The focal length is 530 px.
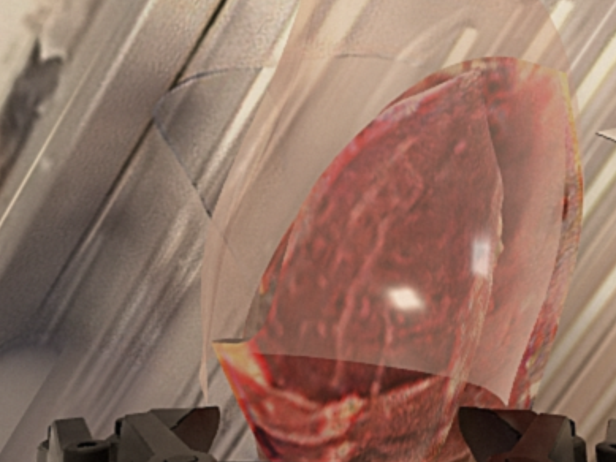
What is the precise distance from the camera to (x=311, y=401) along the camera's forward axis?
184 millimetres

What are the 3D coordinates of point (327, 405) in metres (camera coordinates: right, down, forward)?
(0.007, 0.059, 0.183)

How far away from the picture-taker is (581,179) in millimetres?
190

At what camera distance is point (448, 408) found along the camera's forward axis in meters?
0.176

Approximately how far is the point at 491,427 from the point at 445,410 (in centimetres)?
3.3

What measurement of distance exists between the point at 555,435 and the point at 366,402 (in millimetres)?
92

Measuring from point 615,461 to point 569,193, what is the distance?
0.136 m

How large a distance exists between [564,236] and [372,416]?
0.311 feet

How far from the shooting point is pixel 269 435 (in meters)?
0.189

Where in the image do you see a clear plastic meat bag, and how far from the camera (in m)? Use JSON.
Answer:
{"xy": [336, 250], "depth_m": 0.158}

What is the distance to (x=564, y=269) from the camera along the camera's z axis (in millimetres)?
190

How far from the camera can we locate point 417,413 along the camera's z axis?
178 mm

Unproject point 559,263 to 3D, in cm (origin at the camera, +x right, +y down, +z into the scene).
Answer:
(9.3, 1.2, 19.0)

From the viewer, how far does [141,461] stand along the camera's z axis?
0.094 m

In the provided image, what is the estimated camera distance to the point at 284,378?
0.184 meters
